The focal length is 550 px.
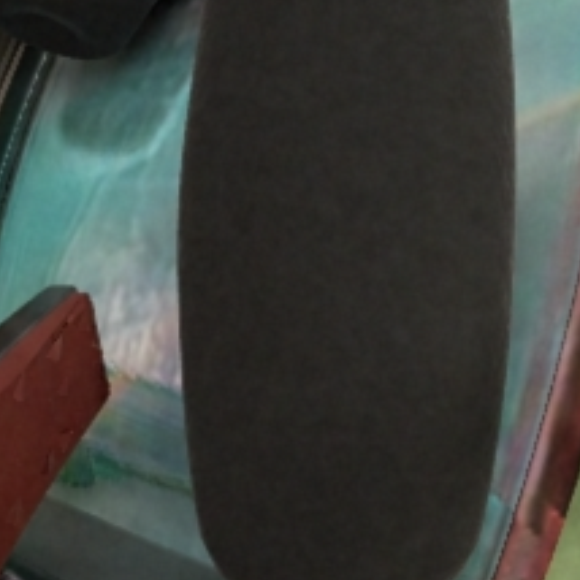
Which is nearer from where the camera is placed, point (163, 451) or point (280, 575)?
point (280, 575)

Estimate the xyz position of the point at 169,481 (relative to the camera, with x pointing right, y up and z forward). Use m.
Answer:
(-0.030, -0.045, 0.125)

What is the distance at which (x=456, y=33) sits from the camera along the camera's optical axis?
0.214 ft

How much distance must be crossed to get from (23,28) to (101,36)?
0.028m

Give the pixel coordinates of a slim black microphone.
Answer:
[12, 66]

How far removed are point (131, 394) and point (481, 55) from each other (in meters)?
0.107

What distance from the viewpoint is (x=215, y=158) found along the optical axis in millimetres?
67

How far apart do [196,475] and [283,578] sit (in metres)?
0.019

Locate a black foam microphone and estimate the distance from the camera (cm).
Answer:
(345, 231), 6.0 cm

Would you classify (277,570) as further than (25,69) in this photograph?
No

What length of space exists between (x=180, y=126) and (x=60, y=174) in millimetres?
41

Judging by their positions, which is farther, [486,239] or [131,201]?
[131,201]

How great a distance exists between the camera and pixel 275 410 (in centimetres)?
6.1

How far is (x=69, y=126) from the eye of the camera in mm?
151

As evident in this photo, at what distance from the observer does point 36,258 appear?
5.84 inches

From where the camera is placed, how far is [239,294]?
64mm

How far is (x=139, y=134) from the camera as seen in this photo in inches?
5.53

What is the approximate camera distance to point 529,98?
4.19 inches

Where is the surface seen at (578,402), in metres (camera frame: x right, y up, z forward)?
(0.056, -0.022, 0.095)
